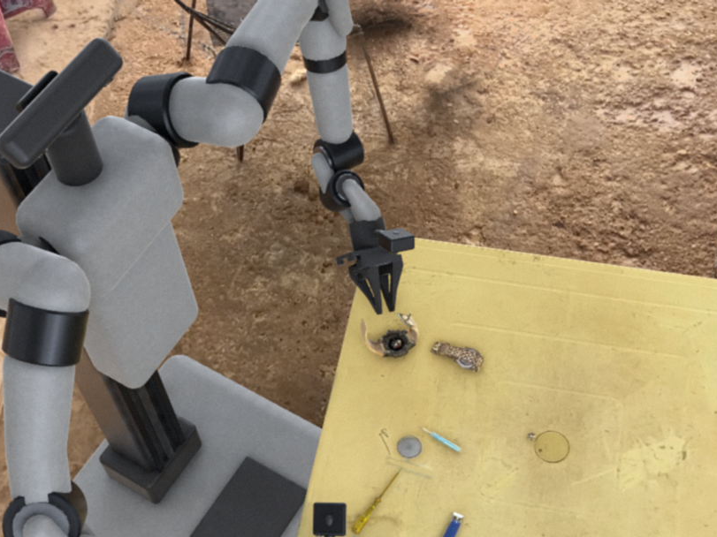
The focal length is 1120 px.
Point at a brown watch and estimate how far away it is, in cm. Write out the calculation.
Pixel: (472, 359)
Opposite edges: (435, 342), (481, 364)
Span in pixels = √((481 − 435)² + (364 − 342)²) = 51 px
Physical span ≈ 8.1 cm
Distance from the camera = focal length × physical span ÷ span in pixels = 1120 × 8.1 ÷ 51 = 177.9 cm
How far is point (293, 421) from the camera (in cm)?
225.5
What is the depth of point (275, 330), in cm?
258.3
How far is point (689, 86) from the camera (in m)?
2.876
